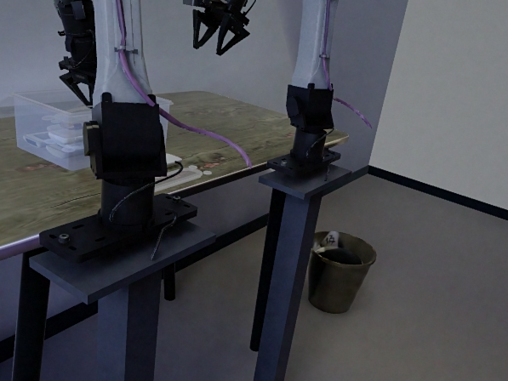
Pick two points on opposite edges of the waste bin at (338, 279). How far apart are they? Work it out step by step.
True size ~ 32.7 cm
Opposite edges: (331, 313), (347, 233)
Size in pixels = sqrt((347 - 331)**2 + (313 - 233)**2) = 82 px
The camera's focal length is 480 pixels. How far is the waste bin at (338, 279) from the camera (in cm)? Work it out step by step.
Distance = focal length * true size / size in pixels = 480 * 32.7 / 82 = 191.4 cm
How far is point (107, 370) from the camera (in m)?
0.658
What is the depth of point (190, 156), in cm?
100.2
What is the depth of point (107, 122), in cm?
53.8
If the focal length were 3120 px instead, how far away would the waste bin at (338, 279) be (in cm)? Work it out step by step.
Distance = focal length * true size / size in pixels = 3120 * 32.7 / 82 = 1244.2 cm
